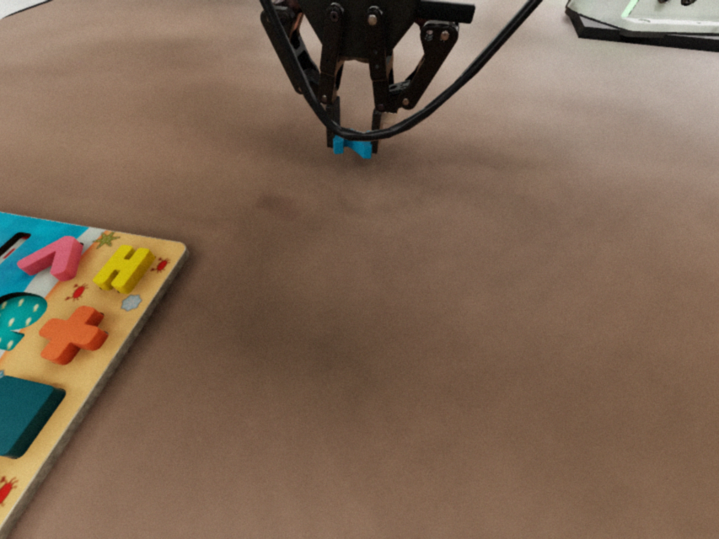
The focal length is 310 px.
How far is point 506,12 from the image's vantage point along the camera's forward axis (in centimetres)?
59.4

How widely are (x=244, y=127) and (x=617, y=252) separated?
361mm

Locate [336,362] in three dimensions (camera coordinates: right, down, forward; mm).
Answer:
(-15, 56, 185)

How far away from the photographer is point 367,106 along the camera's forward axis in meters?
0.368

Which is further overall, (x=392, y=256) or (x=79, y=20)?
(x=79, y=20)

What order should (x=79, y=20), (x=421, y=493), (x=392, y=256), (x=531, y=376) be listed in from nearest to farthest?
(x=421, y=493)
(x=531, y=376)
(x=392, y=256)
(x=79, y=20)

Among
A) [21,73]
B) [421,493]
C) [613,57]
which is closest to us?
[421,493]

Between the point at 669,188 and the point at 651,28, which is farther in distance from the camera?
the point at 651,28

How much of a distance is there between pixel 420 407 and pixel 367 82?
39.3 centimetres

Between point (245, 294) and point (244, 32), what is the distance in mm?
506

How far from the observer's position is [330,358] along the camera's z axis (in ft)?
0.613

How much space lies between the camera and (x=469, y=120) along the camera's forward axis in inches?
14.07

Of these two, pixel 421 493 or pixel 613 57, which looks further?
pixel 613 57

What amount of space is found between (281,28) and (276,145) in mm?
194

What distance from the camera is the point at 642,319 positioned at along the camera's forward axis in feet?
0.697

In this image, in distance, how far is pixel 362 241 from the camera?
0.243 meters

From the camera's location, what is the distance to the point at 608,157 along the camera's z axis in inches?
12.71

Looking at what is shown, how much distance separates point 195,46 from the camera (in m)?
0.459

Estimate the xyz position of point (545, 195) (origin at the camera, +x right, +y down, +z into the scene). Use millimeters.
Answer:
(164, -65, 284)

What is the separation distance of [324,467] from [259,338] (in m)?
0.081

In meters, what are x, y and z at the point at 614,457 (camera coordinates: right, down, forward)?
(0.128, 0.096, 0.163)

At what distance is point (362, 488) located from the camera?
15.0 cm

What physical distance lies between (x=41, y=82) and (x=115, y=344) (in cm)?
43.3
